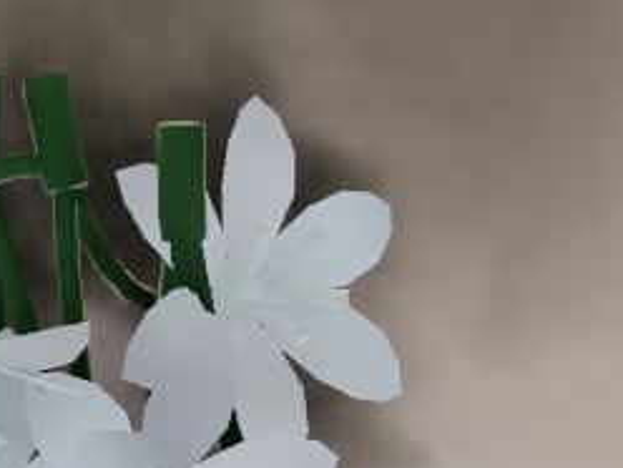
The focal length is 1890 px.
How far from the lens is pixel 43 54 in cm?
15.8

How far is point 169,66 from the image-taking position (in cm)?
15.9

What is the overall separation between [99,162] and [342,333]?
26 mm

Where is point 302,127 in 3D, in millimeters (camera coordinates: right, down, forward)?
(-1, -9, 162)

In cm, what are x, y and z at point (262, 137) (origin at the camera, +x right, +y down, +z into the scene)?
(-0.4, -0.8, 15.6)

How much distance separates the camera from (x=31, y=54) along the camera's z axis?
0.517 ft

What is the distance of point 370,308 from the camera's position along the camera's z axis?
0.168 m

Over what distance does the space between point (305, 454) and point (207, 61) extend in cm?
3.4

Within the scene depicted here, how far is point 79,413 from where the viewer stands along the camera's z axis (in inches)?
5.57

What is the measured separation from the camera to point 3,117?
0.522 feet

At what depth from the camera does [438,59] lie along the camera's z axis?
0.161 m

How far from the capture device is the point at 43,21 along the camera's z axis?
0.157 m

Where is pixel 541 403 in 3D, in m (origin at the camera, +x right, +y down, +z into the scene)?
(0.021, 0.015, 0.172)

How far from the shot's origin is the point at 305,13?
6.24 inches
